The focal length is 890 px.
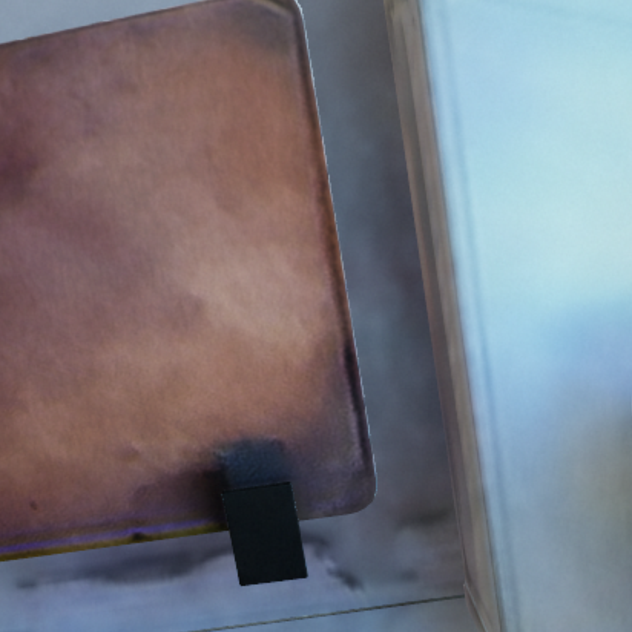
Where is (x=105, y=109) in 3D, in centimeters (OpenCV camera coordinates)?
(-9.5, -9.2, 38.7)

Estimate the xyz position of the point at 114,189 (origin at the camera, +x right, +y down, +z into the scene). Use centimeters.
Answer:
(-9.2, -5.8, 39.6)

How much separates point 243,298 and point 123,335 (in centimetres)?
5.9

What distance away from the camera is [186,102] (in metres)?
0.389

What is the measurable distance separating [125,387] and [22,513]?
0.282 ft

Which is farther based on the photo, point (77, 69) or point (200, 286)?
point (200, 286)

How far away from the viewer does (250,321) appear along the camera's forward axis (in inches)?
16.29

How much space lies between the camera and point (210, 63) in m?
0.385

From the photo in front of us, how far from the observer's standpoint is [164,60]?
38.4 centimetres

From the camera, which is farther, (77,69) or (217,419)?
(217,419)

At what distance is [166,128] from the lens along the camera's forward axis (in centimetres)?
39.1

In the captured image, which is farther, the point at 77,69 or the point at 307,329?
the point at 307,329

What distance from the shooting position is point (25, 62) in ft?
1.248

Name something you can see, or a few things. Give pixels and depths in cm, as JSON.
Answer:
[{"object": "brown chopping board", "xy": [9, 332], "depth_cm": 40.9}]

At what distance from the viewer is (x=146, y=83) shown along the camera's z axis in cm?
38.6

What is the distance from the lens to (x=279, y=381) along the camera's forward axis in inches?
16.59

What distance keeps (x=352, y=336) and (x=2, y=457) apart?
0.180 m

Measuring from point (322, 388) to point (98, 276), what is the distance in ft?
0.384
